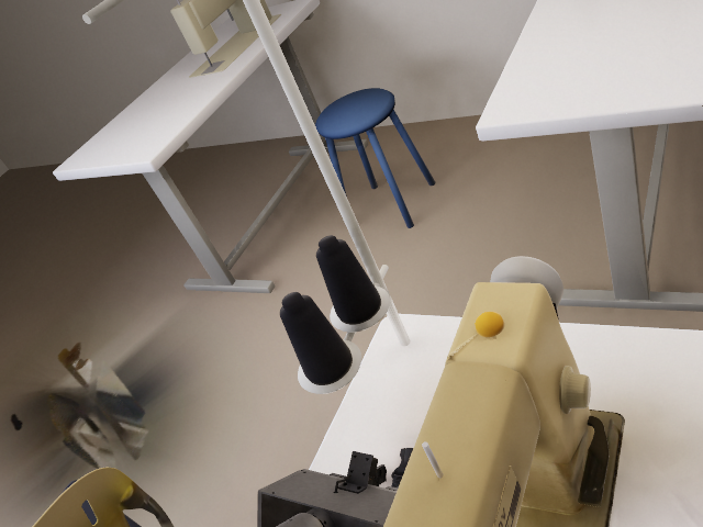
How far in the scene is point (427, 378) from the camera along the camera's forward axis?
914 millimetres

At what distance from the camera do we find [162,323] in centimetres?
256.6

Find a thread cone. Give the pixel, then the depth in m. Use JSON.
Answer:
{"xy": [339, 258], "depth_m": 0.789}

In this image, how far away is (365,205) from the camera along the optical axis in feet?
8.807

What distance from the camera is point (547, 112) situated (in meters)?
1.336

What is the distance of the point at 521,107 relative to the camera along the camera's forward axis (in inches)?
54.75

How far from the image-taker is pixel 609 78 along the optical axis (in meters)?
1.350

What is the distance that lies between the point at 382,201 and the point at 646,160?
3.272ft

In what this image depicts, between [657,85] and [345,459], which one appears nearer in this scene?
[345,459]

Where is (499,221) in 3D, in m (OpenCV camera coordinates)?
(0.527, -0.151, 2.292)

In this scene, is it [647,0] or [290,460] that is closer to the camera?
[647,0]

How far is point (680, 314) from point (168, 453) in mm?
1550

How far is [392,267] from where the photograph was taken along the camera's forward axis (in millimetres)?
2311

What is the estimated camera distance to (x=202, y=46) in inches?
91.76

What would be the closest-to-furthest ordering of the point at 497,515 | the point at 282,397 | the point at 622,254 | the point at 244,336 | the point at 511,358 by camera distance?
the point at 497,515 → the point at 511,358 → the point at 622,254 → the point at 282,397 → the point at 244,336

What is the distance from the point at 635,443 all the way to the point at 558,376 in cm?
17.7

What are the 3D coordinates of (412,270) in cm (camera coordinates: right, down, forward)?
(21.4, 2.5, 225.7)

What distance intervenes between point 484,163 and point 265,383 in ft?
4.121
